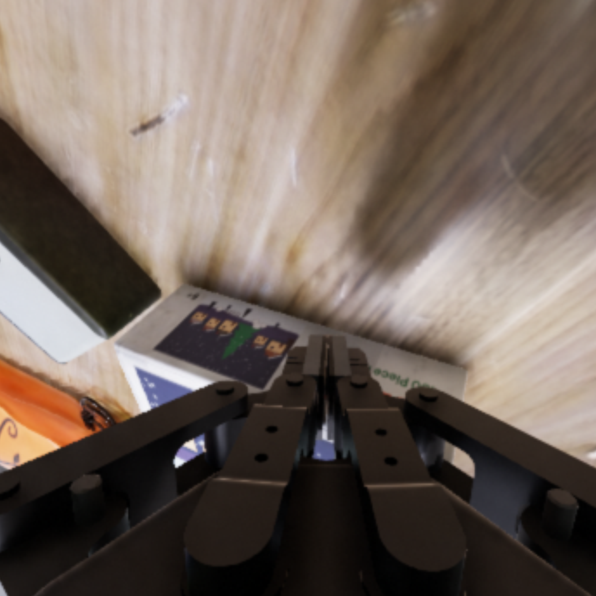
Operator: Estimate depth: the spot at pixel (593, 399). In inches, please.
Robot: 6.3 inches
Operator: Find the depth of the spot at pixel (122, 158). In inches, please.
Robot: 7.7 inches
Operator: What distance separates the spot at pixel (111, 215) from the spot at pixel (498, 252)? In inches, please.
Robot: 7.5 inches
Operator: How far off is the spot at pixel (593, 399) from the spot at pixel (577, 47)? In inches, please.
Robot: 5.2 inches
